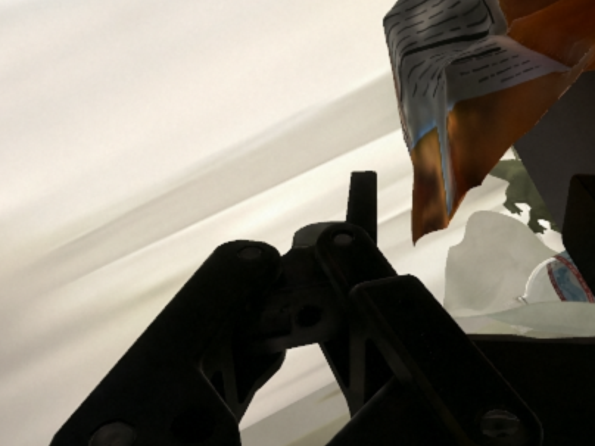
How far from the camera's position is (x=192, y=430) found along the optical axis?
8.3 centimetres

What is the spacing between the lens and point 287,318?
0.409 feet

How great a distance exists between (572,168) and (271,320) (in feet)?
0.573

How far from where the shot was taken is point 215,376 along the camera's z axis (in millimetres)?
103

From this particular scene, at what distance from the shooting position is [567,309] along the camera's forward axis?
1.383 ft

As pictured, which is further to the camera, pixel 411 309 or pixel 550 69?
pixel 550 69

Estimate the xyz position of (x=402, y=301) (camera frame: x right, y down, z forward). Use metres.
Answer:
(0.017, 0.012, 0.094)

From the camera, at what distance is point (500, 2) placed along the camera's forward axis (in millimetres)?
169

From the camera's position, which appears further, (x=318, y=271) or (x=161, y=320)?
(x=318, y=271)

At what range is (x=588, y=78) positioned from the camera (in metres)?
0.199

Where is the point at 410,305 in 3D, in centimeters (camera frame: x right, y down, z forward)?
(1.8, 1.3, 9.3)

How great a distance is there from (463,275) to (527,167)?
0.988ft

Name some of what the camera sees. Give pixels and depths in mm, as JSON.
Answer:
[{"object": "orange snack bag", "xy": [525, 2], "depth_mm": 158}]

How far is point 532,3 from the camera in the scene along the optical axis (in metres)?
0.158

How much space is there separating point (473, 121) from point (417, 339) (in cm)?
8.4

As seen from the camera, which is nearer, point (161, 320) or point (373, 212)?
point (161, 320)

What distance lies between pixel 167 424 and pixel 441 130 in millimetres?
129

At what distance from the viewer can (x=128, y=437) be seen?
0.079 meters
